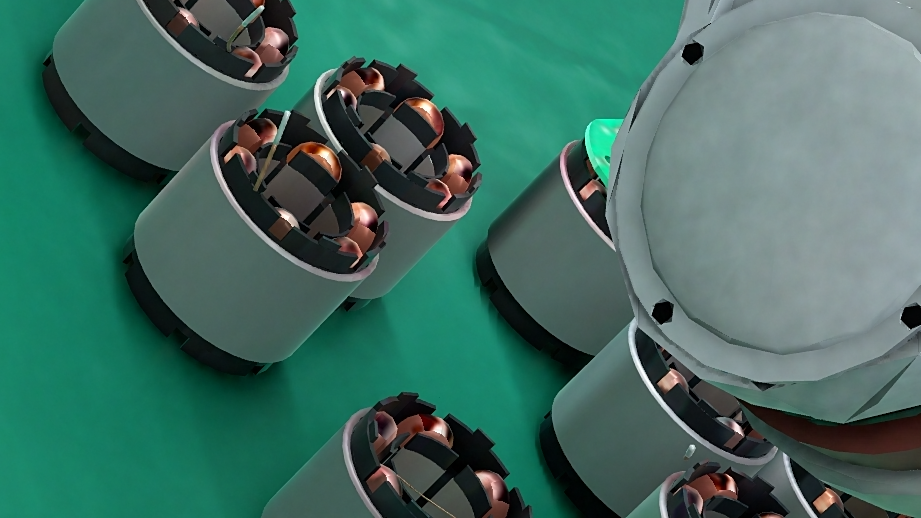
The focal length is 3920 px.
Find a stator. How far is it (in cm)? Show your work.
Pixel: (247, 230)
Edge pixels: (178, 328), (337, 154)
Span in pixels = √((337 - 178)² + (328 - 154)²) = 236 px
Actual span ≈ 5.2 cm
Depth = focal length × actual span / span in pixels = 3920 × 5.2 / 236 = 86.4 cm
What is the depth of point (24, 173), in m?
0.835
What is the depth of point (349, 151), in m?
0.855
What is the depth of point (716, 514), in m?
0.856
